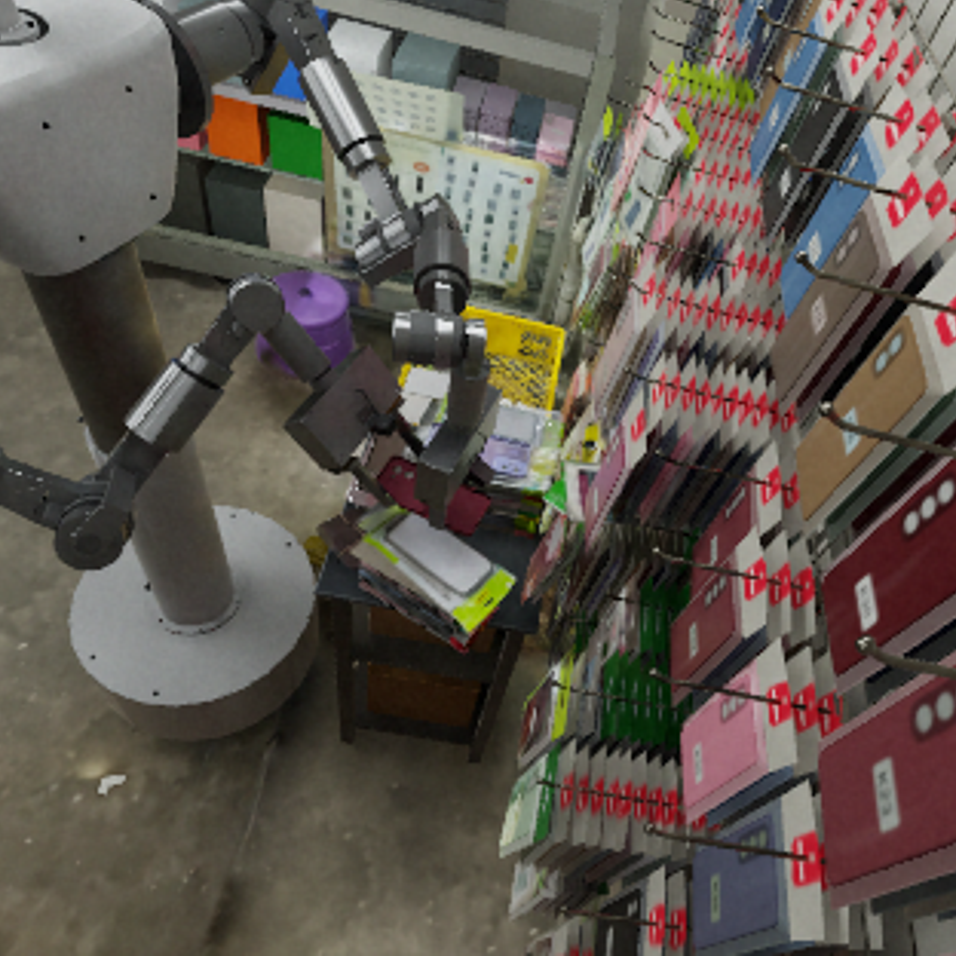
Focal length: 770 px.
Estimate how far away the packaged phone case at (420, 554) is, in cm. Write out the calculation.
Physical span ≈ 22.0 cm
Opposite edges: (377, 524), (493, 606)
Apparent span = √((493 − 377)² + (606 − 524)²) = 142 px
Depth = focal length × physical span ÷ apparent span = 770 × 22.0 ÷ 142 = 119.3 cm
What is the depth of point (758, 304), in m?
0.93
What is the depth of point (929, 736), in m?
0.39
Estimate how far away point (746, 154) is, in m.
1.19
